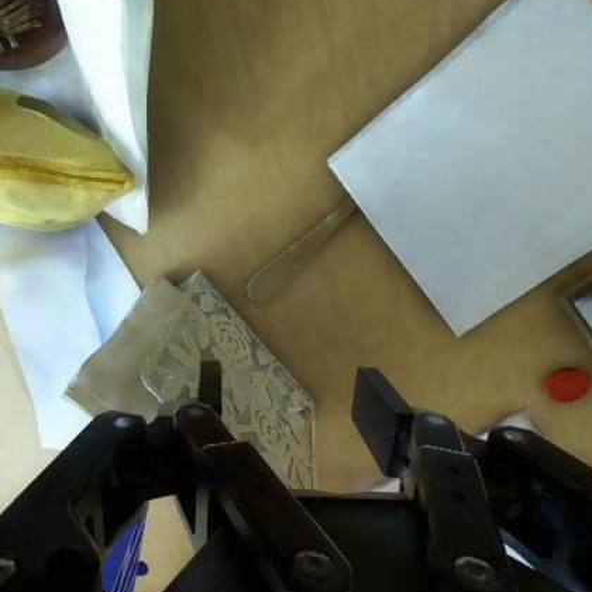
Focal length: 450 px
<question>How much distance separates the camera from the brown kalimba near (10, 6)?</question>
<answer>Approx. 25.8 centimetres</answer>
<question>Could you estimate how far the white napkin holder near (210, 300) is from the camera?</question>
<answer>Approx. 34.2 centimetres</answer>
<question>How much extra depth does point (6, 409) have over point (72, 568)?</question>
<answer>Approx. 33.7 centimetres</answer>
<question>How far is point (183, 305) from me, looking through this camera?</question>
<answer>Approx. 30.2 centimetres</answer>
